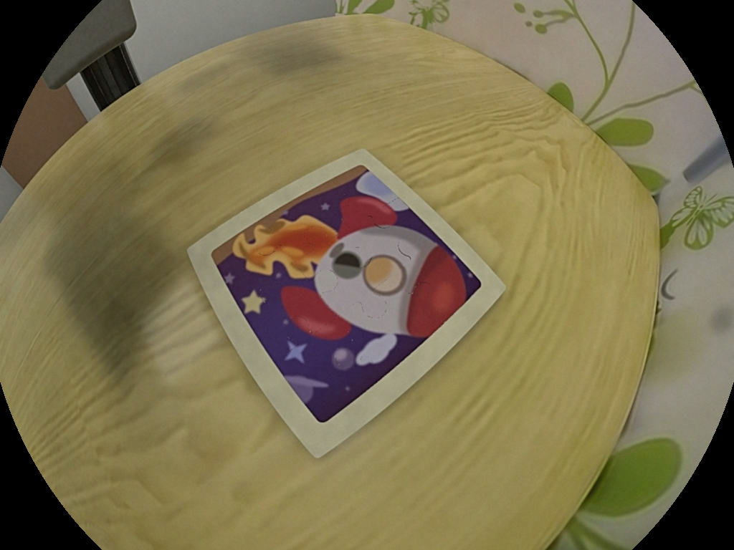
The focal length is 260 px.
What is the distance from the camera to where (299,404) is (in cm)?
8.6

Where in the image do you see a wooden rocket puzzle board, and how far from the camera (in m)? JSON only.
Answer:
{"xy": [363, 411], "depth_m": 0.088}

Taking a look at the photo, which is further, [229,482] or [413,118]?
[413,118]

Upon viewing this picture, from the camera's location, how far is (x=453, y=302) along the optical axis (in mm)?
108

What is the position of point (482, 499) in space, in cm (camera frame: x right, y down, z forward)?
(5.0, 9.8, 7.7)

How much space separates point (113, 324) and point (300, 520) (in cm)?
13.0

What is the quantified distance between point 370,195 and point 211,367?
0.108 m

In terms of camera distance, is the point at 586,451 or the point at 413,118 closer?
the point at 586,451

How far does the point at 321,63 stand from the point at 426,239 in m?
0.223

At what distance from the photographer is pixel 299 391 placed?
8.8 cm

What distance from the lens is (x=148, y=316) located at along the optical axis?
0.313ft

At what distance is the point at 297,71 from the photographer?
7.50 inches

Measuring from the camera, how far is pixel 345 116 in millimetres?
160

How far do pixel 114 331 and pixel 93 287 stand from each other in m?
0.039

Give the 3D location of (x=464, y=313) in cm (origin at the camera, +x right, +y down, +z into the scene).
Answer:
(4.2, 1.6, 10.6)

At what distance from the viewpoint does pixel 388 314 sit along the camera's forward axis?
0.103m

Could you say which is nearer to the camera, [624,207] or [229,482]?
[229,482]

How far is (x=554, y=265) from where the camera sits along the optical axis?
0.127 meters
